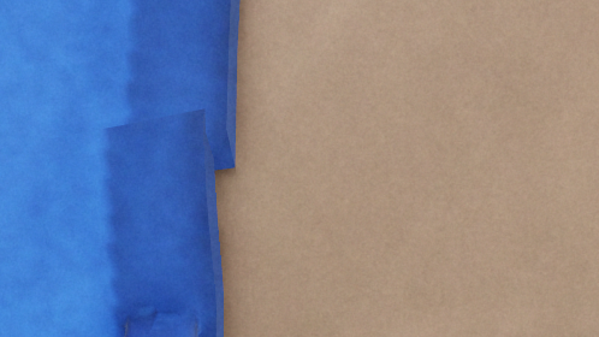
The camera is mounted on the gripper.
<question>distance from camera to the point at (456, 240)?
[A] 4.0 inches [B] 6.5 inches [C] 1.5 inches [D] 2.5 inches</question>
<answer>B</answer>
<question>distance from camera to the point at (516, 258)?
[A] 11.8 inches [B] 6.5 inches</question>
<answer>B</answer>
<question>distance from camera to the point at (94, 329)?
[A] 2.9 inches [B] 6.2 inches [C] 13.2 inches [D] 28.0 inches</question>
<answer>B</answer>
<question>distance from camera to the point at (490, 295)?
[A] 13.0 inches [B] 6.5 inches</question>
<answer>B</answer>
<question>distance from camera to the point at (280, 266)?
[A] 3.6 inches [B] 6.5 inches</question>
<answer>B</answer>
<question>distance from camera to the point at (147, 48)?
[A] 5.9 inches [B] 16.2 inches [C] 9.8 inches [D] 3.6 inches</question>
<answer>A</answer>
